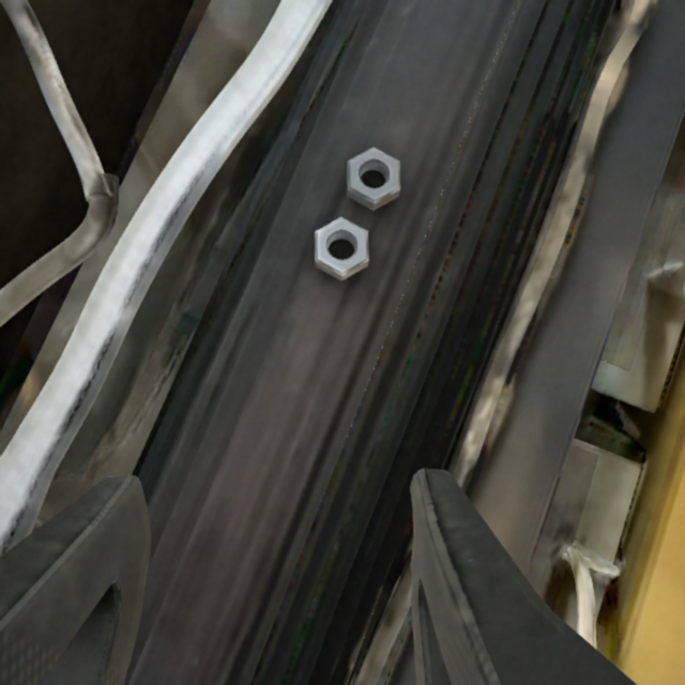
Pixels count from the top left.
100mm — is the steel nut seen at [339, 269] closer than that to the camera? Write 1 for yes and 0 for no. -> 0
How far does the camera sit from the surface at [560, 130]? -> 282mm.
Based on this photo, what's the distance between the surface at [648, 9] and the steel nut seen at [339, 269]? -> 193mm.
